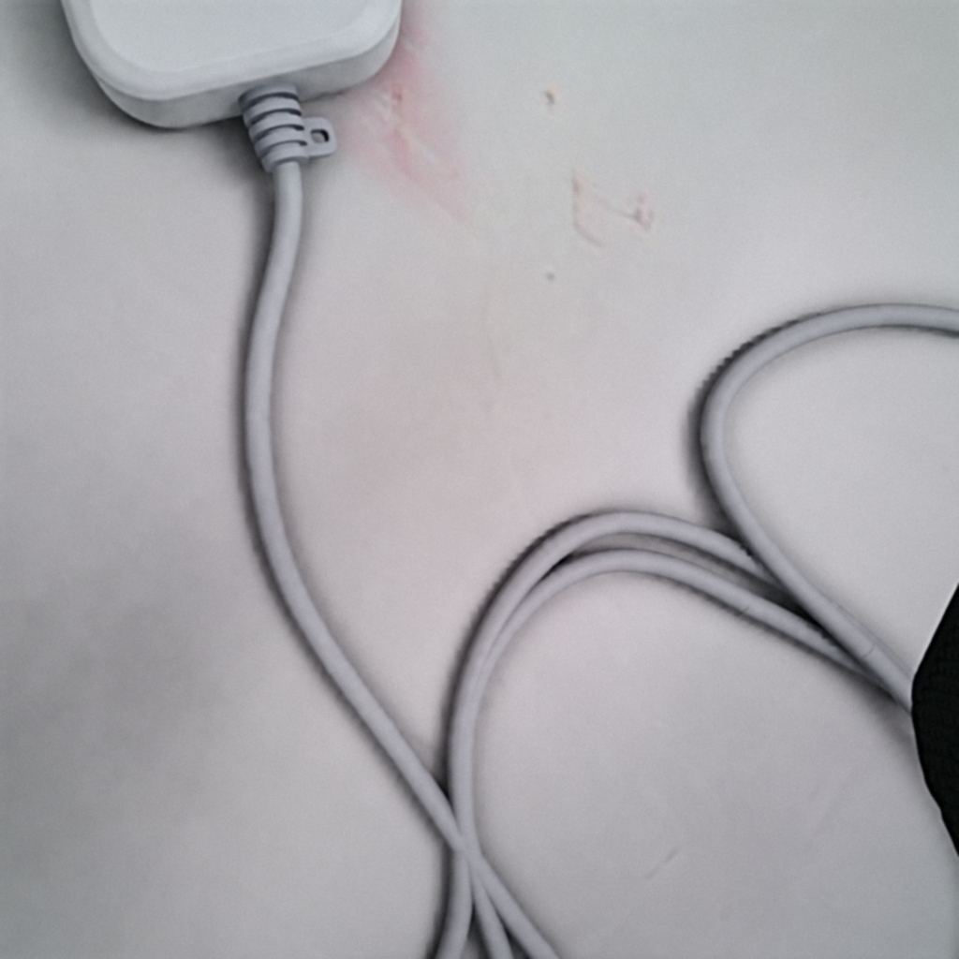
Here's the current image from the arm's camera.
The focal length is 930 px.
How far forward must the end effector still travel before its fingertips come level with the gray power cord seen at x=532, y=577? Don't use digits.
One hundred two millimetres
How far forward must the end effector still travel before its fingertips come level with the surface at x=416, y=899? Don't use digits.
Fifty-five millimetres
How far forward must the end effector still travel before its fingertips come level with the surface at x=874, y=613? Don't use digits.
One hundred eleven millimetres
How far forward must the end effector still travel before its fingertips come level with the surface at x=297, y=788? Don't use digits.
Sixty-nine millimetres
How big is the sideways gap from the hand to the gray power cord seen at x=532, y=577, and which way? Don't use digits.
Right sixteen millimetres
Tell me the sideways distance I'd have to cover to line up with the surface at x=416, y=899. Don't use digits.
Left thirteen millimetres
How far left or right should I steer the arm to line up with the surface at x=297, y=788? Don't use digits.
Left forty-three millimetres
